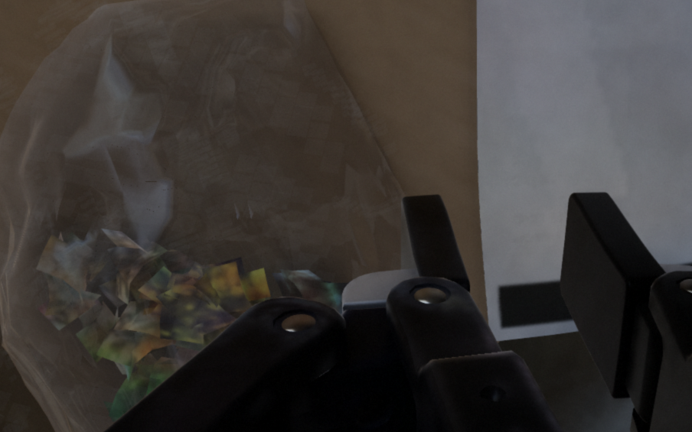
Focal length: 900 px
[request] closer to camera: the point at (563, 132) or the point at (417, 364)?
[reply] That would be the point at (417, 364).
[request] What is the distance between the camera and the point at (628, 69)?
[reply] 283 millimeters from the camera.
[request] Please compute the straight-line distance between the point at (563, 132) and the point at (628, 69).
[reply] Best guess: 28 millimeters.
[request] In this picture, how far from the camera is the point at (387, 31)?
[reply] That's 277 millimeters.
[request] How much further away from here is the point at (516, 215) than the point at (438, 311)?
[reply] Roughly 180 millimeters.
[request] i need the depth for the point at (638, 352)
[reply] I'd say 134 millimeters.
